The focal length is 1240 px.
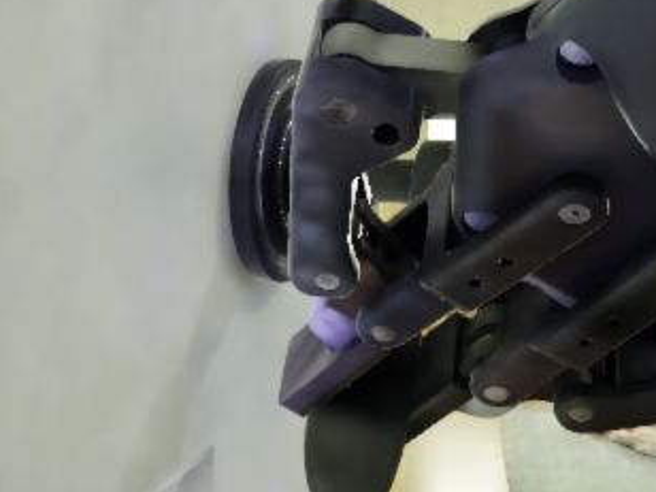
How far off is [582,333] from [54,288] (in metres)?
0.11

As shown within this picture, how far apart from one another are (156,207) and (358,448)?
7.4 cm

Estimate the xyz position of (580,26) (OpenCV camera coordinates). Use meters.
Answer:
(0.041, -0.036, 0.204)

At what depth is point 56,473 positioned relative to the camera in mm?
259

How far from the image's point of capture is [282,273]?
353 mm

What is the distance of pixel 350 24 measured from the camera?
22.7 cm

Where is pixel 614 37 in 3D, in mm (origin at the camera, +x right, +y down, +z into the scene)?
(45, -33, 197)

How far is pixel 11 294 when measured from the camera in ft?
0.78

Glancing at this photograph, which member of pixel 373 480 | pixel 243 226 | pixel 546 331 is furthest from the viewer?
pixel 243 226

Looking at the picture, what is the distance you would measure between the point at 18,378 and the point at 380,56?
9.4 cm

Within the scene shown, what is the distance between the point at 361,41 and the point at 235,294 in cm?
13.2

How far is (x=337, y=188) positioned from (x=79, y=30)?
0.06 m

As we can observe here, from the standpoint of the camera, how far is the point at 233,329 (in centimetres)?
34.2

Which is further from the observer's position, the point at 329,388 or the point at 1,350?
the point at 329,388

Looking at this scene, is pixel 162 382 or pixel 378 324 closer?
pixel 378 324

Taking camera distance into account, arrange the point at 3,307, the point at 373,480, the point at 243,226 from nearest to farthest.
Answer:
1. the point at 3,307
2. the point at 373,480
3. the point at 243,226

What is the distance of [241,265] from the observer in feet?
1.13

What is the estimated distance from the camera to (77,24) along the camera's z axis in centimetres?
25.1

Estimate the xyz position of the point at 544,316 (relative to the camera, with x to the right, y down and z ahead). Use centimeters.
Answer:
(4.5, 1.5, 26.0)

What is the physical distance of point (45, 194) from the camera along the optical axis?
0.804 ft

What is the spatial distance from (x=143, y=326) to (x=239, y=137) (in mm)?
65

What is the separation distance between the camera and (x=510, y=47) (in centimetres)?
21.5
